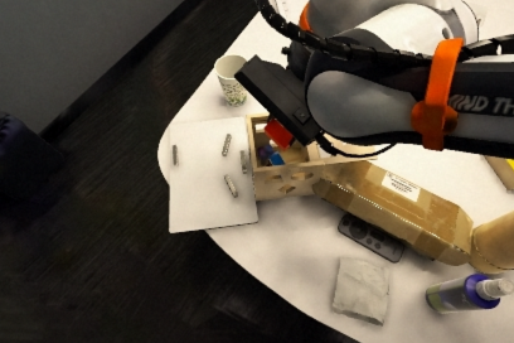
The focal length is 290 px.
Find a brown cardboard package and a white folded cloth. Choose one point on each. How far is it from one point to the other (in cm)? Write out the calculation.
Brown cardboard package: at (376, 194), depth ≈ 59.4 cm
White folded cloth: at (359, 298), depth ≈ 56.7 cm
Offset in the image plane ≈ 20.6 cm
Depth offset = 59.4 − 56.7 = 2.7 cm
Total distance = √(offset in the image plane² + depth offset²) = √(20.6² + 2.7²) = 20.8 cm
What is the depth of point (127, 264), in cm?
139.1
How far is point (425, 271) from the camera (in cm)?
59.5
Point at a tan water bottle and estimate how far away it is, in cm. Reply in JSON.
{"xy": [512, 244], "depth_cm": 48.7}
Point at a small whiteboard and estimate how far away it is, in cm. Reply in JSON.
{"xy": [205, 199], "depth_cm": 67.7}
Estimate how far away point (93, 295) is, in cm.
133.0
